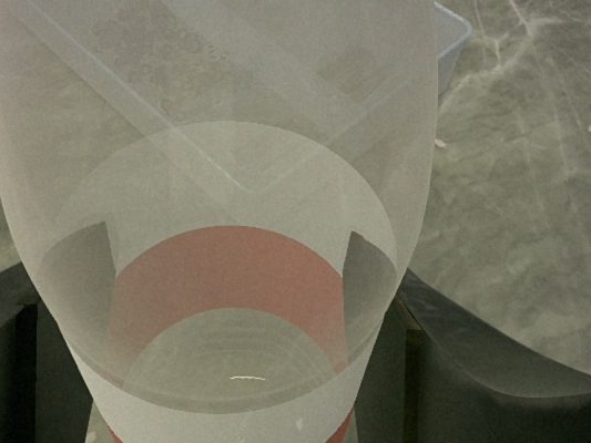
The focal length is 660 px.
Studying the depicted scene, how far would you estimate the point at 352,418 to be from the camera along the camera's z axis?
0.24 meters

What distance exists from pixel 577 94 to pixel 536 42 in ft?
0.13

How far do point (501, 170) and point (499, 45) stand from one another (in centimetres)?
8.5

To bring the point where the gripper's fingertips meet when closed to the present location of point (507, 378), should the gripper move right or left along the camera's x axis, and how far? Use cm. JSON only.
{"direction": "right", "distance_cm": 3.7}

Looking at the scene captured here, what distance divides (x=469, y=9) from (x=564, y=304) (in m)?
0.18

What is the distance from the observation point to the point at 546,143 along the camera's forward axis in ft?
1.03

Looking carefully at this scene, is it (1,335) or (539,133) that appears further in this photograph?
(539,133)

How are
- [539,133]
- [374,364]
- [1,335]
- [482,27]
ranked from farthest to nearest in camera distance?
1. [482,27]
2. [539,133]
3. [374,364]
4. [1,335]

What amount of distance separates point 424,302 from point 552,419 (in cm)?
5.0

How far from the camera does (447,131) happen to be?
0.32 metres

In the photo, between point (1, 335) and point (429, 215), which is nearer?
point (1, 335)

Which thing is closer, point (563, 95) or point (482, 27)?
point (563, 95)

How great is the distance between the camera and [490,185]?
0.980 ft

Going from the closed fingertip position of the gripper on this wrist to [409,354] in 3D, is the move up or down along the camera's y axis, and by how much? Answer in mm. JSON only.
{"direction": "down", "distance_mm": 20}

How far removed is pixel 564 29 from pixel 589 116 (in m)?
0.06

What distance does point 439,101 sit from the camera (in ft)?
1.07

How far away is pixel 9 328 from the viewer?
91 mm

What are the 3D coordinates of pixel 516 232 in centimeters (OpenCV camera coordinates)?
(9.5, 0.5, 28.5)

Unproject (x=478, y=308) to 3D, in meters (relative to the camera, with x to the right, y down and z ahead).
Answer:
(0.073, 0.035, 0.264)

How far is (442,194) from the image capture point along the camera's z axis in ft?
0.97

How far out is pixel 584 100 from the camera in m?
0.33

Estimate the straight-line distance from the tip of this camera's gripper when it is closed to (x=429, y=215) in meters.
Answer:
0.16

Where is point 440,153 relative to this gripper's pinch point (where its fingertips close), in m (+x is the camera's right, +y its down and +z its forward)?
(0.081, -0.031, 0.162)

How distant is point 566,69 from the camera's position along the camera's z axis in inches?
13.55

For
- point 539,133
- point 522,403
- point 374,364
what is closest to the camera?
point 522,403

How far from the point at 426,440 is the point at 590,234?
0.23m

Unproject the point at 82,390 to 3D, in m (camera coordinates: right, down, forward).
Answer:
(-0.041, 0.033, 0.125)
